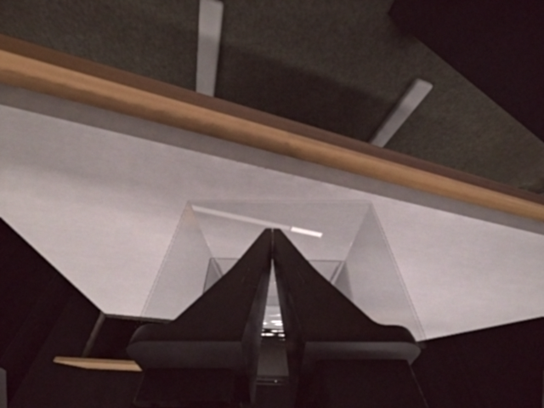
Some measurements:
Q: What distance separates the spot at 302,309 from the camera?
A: Roughly 2.5 in.
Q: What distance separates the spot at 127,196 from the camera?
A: Roughly 7.2 in.
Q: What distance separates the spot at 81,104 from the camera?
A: Roughly 5.6 in.
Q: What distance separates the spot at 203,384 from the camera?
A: Roughly 2.3 in.
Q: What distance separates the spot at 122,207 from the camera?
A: Roughly 7.7 in.
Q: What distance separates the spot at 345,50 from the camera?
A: Roughly 27.3 in.
